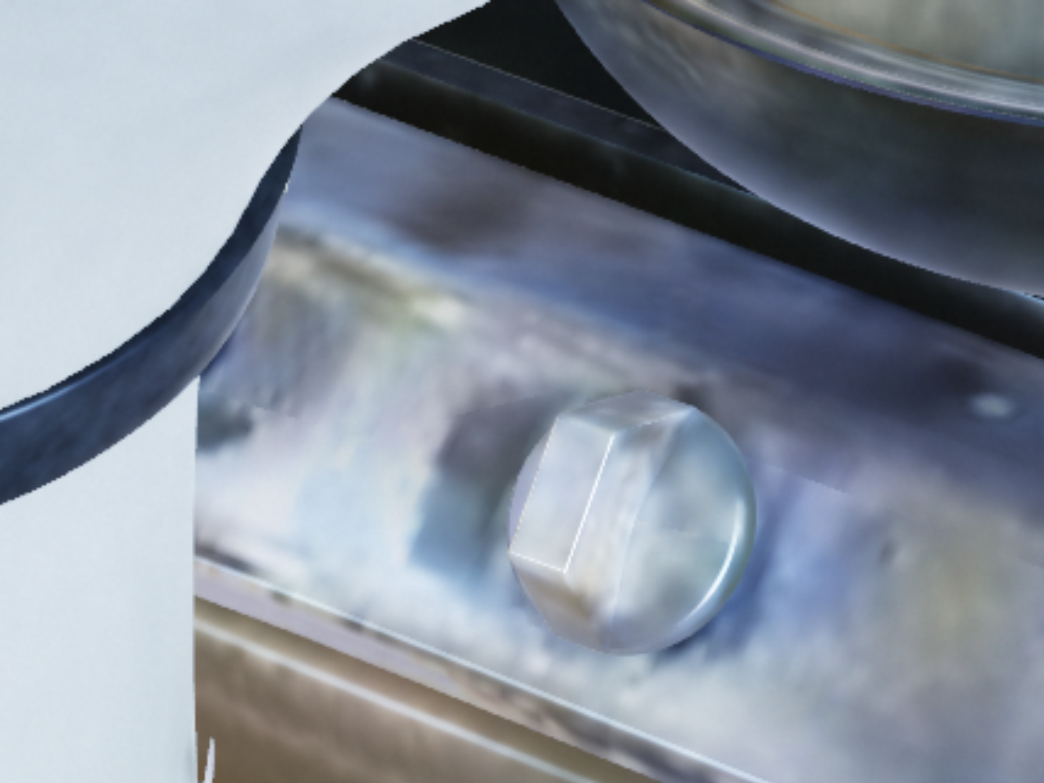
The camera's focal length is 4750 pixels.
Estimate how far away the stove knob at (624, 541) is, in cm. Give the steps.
True size ≈ 4.9 cm
Edge pixels: (589, 648), (672, 400)
Size in pixels = √((672 − 589)² + (648 − 400)²) = 262 px
Distance from the camera = focal length × true size / size in pixels = 4750 × 4.9 / 262 = 88.8 cm
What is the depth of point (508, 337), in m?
0.920
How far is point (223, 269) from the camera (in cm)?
47.9
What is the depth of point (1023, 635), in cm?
87.1
